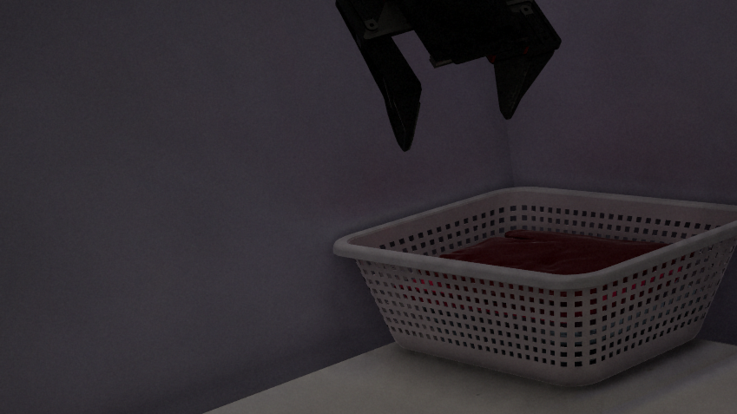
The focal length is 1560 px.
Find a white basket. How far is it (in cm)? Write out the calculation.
Pixel: (416, 332)
Edge pixels: (359, 269), (712, 301)
Apparent span = sqrt((712 - 359)**2 + (301 - 269)**2) = 354 px
Actual span ~ 33.3 cm
Depth = focal length * actual span / apparent span = 1560 * 33.3 / 354 = 146.7 cm
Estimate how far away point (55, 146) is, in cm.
133.1
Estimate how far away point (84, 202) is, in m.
1.35
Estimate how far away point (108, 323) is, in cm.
137.7
